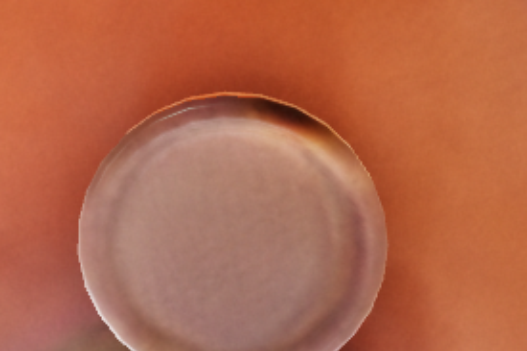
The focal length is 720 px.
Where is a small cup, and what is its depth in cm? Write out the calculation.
Position in the image: (255, 221)
Opposite edges: (78, 239), (387, 239)
Size in the image = 387 - 78 = 309 px
Physical size ~ 4.0 cm
Distance = focal length * physical size / size in the image = 720 * 4.0 / 309 = 9.3 cm
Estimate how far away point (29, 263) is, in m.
0.125
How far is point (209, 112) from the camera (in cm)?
8.9
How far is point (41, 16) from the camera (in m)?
0.113
